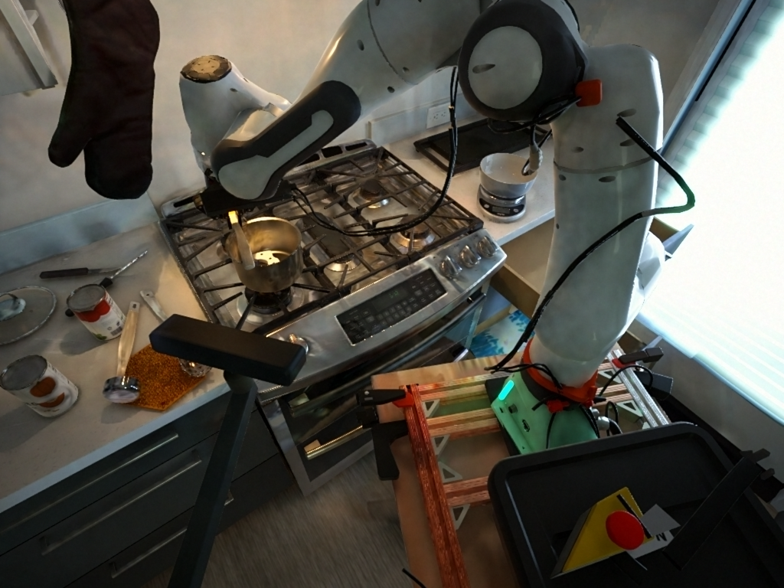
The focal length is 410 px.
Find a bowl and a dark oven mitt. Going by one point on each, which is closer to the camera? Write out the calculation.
Bowl: at (505, 175), depth ≈ 135.6 cm
Dark oven mitt: at (119, 153), depth ≈ 75.8 cm
Compare the depths: 75.8 < 135.6
Closer: dark oven mitt
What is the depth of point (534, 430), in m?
0.72
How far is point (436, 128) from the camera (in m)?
1.66
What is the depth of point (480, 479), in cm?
73.5
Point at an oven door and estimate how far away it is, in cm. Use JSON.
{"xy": [319, 463], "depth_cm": 139.2}
